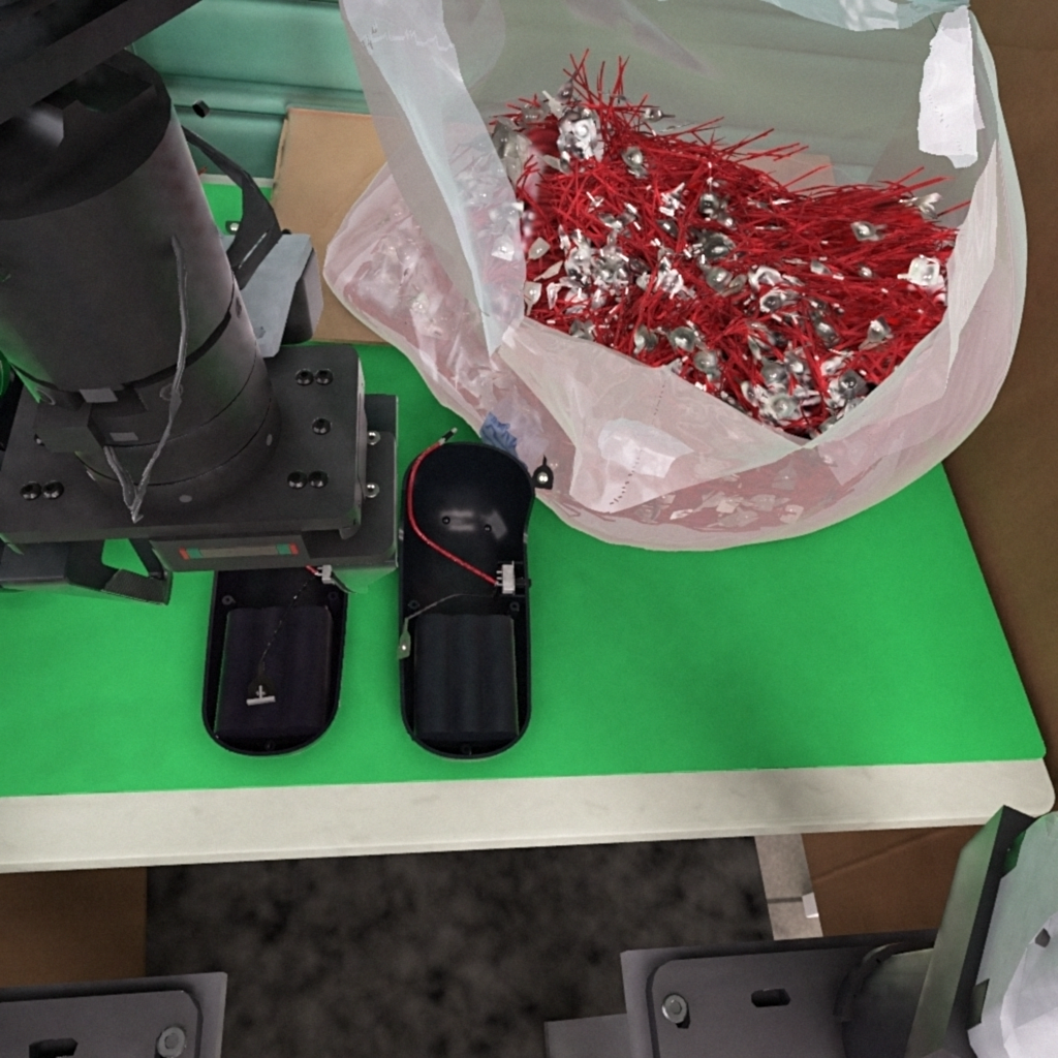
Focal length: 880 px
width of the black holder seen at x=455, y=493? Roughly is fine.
roughly 0.06 meters

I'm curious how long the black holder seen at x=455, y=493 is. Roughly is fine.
roughly 0.14 meters

